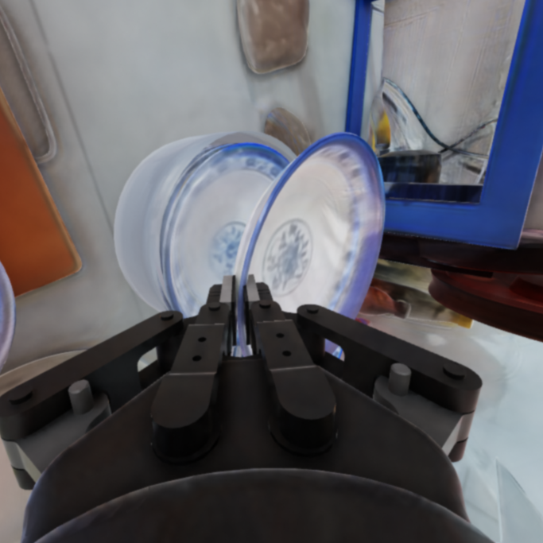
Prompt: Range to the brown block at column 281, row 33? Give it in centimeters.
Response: 33.4

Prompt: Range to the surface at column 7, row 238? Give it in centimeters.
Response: 18.1

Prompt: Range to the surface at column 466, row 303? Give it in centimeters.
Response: 27.5

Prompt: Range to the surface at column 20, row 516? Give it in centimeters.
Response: 11.7

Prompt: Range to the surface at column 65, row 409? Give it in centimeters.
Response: 7.2

